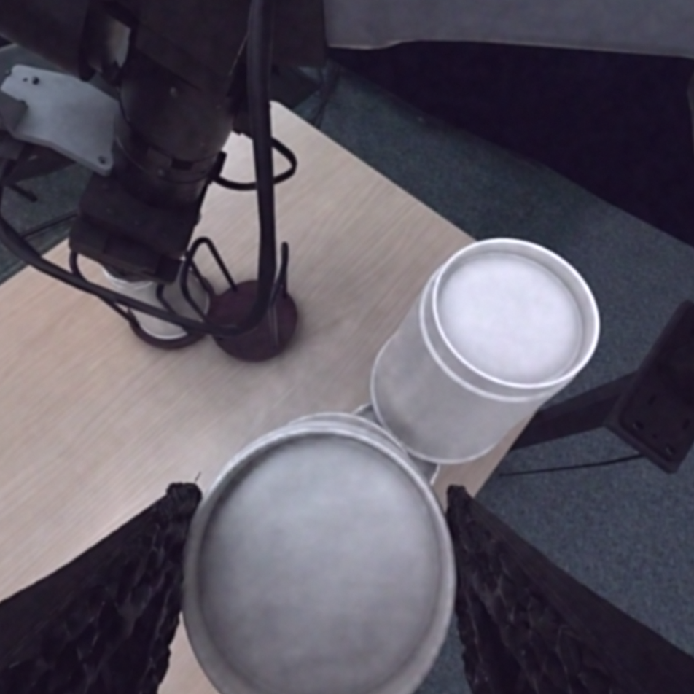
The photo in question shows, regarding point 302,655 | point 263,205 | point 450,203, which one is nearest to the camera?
point 302,655

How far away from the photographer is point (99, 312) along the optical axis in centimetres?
49.0

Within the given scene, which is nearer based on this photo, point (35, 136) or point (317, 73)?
point (35, 136)

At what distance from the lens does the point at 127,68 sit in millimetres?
186

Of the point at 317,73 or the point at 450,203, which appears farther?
the point at 317,73

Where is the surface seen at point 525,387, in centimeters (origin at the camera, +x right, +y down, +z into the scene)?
(5.8, 1.3, 13.0)

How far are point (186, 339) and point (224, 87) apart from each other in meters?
0.35

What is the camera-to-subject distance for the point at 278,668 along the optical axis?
0.279 feet

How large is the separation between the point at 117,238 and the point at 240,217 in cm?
31.5

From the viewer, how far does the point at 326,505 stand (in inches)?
3.71

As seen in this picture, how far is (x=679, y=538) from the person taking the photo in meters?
1.02

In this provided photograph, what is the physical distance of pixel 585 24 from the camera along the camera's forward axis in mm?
139

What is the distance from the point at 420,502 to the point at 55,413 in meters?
0.49

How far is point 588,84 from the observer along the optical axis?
1.18 metres

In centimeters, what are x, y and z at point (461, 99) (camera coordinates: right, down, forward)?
(40.8, -88.1, 140.4)

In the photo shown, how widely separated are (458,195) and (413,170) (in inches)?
7.38

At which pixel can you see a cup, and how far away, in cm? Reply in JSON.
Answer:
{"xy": [326, 585], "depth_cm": 8.9}

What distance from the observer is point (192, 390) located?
45.9 cm
